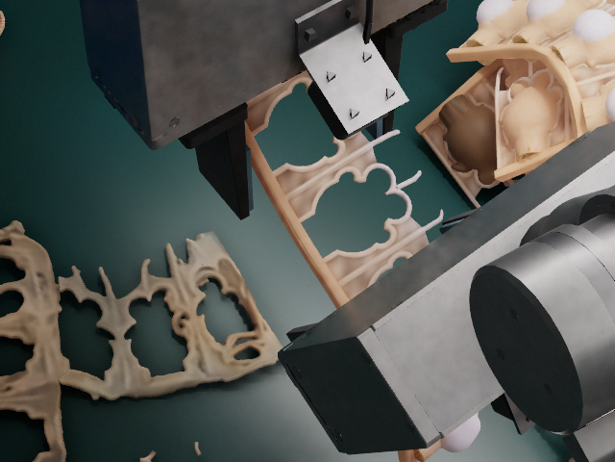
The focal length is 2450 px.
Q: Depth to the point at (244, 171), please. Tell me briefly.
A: Roughly 36.9 inches from the viewpoint.
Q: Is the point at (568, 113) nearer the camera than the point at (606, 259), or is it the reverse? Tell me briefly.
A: the point at (606, 259)
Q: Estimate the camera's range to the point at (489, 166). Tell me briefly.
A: Depth: 47.1 inches.
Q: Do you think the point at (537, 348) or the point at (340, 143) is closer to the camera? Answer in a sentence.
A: The point at (537, 348) sits closer.
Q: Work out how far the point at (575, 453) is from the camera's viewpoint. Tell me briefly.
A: 26.1 inches.
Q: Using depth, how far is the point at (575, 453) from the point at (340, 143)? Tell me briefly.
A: 12.7 inches or so.
